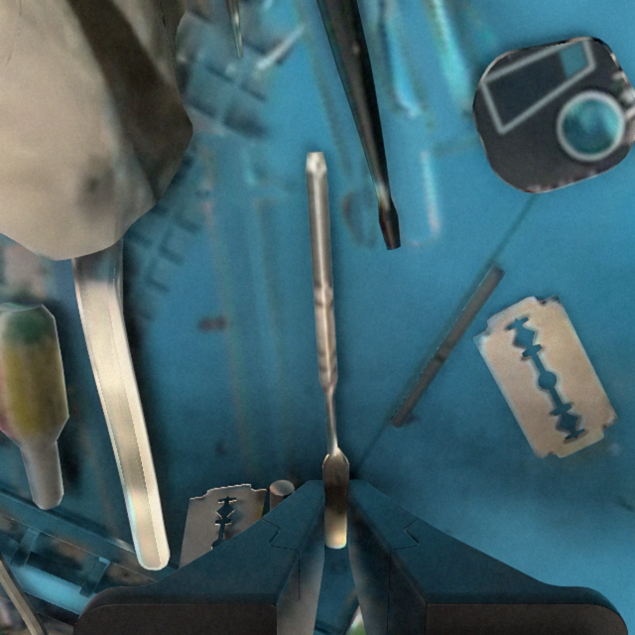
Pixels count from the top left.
### Would you say the long flat strip located at (x=119, y=383) sits under 10 cm away from the camera?
No

### closest to cam between the razor blade located at (x=509, y=360) and the black spudger located at (x=360, y=89)?
Going with the black spudger.

### Based on this photo, what's the distance between the razor blade located at (x=509, y=360) and the long flat strip located at (x=119, y=383)?
Around 9.2 cm.

### How much distance separates the camera from the surface at (x=419, y=520)?
It's roughly 12.3 cm from the lens.

